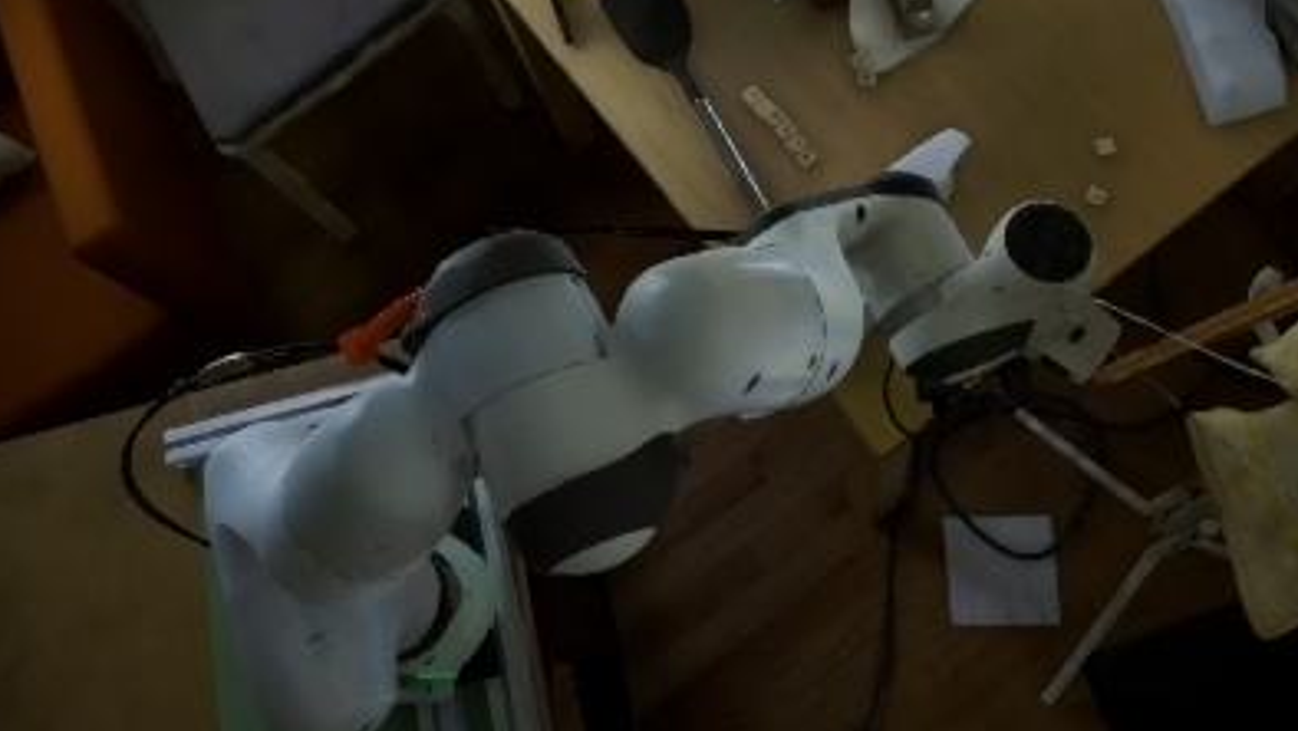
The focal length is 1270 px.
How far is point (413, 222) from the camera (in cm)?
229.6
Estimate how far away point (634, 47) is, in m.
1.495
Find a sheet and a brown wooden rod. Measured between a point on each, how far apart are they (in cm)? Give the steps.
Sheet: at (1013, 584), depth ≈ 195.4 cm
Brown wooden rod: at (1263, 307), depth ≈ 84.0 cm
Difference in the image plane ≈ 50.9 cm
Depth difference = 195.4 - 84.0 = 111.4 cm
Distance = √(difference in the image plane² + depth difference²) = √(50.9² + 111.4²) = 122.5 cm
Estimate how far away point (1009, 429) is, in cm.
203.5
